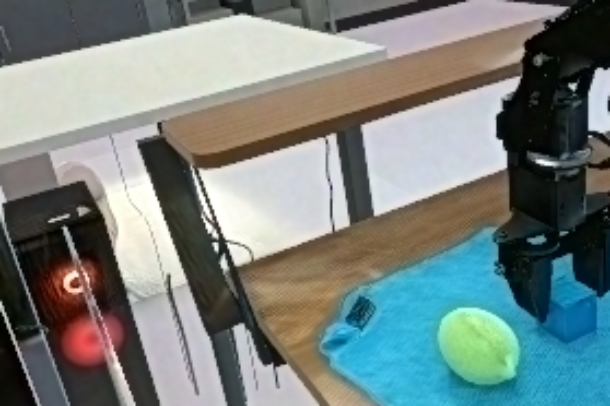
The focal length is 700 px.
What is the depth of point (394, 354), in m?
0.480
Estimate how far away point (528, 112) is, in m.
0.414
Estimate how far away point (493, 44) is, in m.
0.741
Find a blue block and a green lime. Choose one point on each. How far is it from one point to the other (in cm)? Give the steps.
Blue block: pixel (580, 319), depth ≈ 46.1 cm
Green lime: pixel (471, 356), depth ≈ 41.8 cm
Offset in the image plane ≈ 8.0 cm
Depth offset = 46.1 - 41.8 = 4.3 cm
Distance = √(offset in the image plane² + depth offset²) = √(8.0² + 4.3²) = 9.1 cm
